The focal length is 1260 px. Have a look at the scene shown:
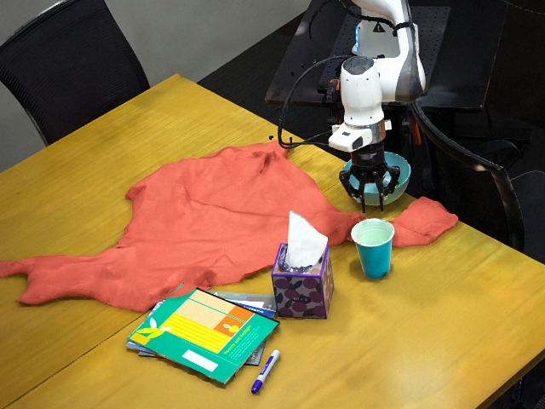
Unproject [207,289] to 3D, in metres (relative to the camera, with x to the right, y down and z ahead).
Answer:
(-0.152, 0.197, 2.919)

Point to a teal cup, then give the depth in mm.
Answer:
(376, 261), 2834 mm

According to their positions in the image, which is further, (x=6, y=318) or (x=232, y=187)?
(x=232, y=187)

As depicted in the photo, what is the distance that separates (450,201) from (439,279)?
0.482m

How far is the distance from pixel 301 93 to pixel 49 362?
1092 millimetres

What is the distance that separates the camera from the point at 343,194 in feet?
10.308

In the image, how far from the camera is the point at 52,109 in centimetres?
352.3

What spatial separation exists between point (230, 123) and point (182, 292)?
716 millimetres

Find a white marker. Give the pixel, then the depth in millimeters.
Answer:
(266, 371), 2670 millimeters

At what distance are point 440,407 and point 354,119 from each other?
0.639 m

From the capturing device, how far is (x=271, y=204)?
313.4 cm

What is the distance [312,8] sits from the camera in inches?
150.19

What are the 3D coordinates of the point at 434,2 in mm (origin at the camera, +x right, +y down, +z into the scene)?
(484, -604, 3748)

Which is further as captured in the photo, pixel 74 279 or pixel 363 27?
pixel 363 27

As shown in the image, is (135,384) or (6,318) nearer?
(135,384)

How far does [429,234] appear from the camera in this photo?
2.954 meters

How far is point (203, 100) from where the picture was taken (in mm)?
3566

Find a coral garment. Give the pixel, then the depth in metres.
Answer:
(232, 210), 3.138 metres

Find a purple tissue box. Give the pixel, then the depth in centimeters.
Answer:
(310, 285), 273.7 centimeters

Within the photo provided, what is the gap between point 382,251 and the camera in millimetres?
2818

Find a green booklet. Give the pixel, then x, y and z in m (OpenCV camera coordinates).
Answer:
[194,330], at (-0.173, 0.279, 2.793)

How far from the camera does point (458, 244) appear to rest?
2.937 metres
